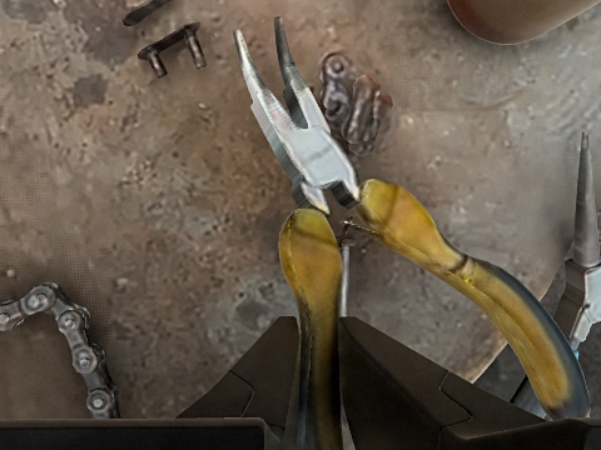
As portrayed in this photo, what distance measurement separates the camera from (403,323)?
0.513ft

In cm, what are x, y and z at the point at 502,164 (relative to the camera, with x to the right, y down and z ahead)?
(6.5, -2.0, 15.5)

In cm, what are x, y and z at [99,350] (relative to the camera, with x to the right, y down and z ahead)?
(-6.5, 4.0, 14.7)

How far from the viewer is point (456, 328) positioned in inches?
6.21

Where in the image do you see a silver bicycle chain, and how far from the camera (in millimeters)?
(77, 330), 142 millimeters

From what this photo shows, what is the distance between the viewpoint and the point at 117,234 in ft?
0.48

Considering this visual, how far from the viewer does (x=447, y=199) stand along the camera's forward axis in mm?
155

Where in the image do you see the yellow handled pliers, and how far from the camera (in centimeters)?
(324, 163), 11.2 centimeters

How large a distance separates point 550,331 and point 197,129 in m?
0.11

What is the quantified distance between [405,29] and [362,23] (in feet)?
0.04

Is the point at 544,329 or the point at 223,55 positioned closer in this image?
the point at 544,329

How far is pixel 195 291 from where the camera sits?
0.15 metres

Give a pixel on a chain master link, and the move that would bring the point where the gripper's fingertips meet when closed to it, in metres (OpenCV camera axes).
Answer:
(154,61), offset (-0.046, -0.076, 0.029)

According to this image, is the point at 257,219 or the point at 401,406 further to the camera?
the point at 257,219

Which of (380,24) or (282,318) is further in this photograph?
(380,24)

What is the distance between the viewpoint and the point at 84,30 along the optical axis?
0.470 feet

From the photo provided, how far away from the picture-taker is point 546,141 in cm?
15.6

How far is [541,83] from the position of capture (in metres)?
0.15

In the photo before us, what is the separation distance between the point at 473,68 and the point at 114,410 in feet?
0.53
